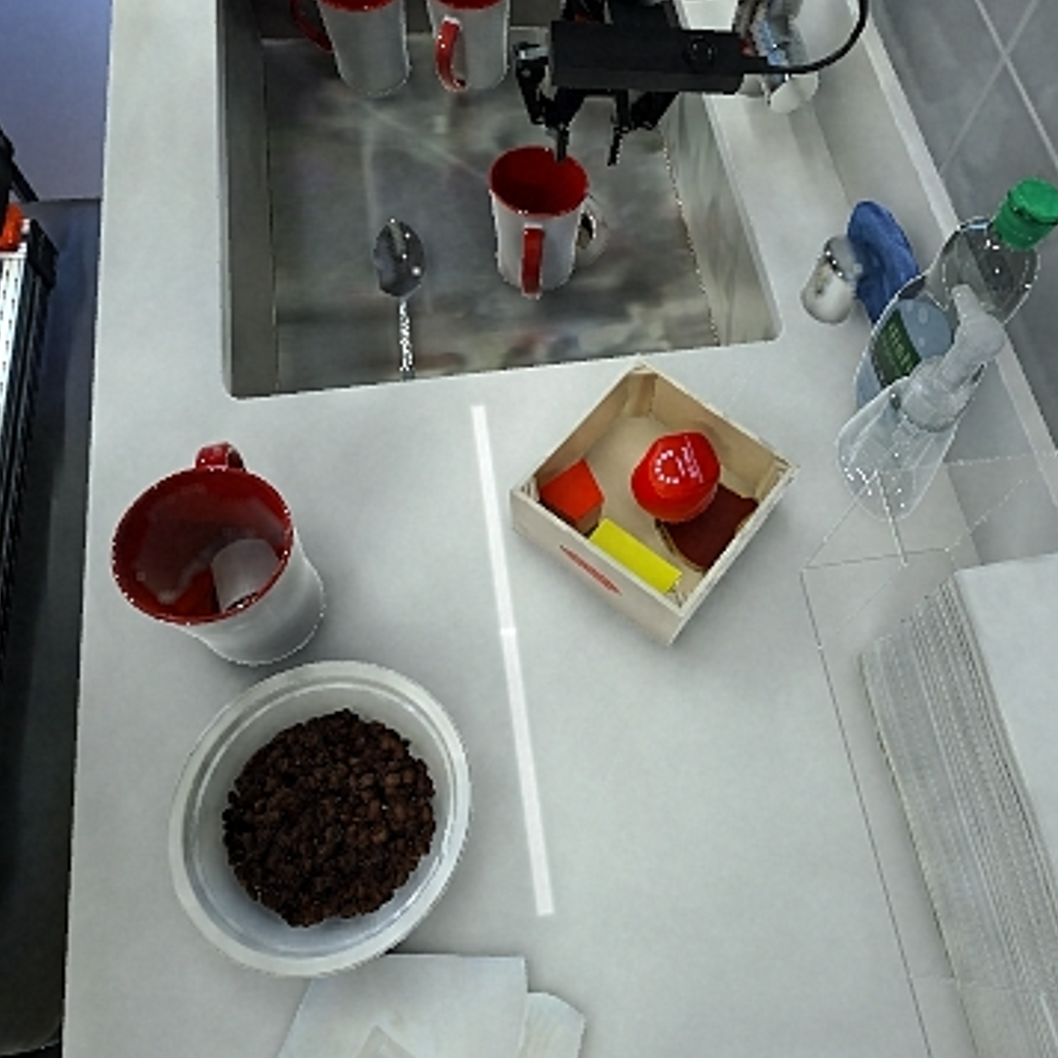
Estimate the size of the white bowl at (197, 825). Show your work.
True size: about 15.4 cm
Edge pixels: (216, 717), (420, 921)
Apparent size = sqrt((420 - 216)^2 + (921 - 717)^2) = 288 px
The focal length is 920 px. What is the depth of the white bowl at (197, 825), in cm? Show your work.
Distance = focal length * true size / apparent size = 920 * 15.4 / 288 = 49.2 cm
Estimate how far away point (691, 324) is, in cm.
91.7
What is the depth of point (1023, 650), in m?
0.447
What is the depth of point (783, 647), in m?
0.606
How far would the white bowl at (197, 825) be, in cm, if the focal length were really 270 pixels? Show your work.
Distance = focal length * true size / apparent size = 270 * 15.4 / 288 = 14.4 cm
